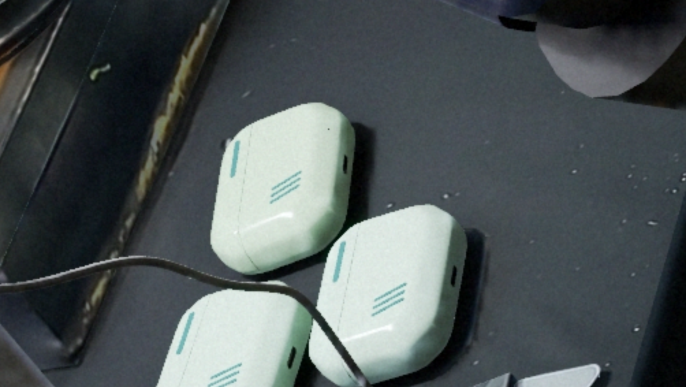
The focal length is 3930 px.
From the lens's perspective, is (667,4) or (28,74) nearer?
(667,4)

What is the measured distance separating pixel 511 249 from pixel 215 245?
0.103 m

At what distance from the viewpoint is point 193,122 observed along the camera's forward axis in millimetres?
1292

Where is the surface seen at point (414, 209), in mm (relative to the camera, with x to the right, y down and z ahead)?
(21, 5, 1160)

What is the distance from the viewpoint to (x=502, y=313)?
1.138 m

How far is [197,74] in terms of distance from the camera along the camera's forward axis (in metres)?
1.307

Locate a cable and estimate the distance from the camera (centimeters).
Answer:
(153,263), 93.4 centimeters

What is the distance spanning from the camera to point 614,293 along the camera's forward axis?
111.8 cm

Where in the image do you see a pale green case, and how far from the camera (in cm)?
[402, 282], 113.8 cm

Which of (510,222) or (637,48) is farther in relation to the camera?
(510,222)

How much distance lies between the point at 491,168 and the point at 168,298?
4.53 inches

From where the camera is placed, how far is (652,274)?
1.115 metres

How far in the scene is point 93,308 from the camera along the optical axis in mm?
1241

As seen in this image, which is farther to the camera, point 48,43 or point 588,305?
point 48,43

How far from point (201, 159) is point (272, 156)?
0.063 m

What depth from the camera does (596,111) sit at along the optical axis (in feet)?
3.876

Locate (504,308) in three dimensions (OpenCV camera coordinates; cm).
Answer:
(4.7, 3.3, 114.0)

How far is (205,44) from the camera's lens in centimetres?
131.4

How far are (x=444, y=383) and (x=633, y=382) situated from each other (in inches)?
2.63
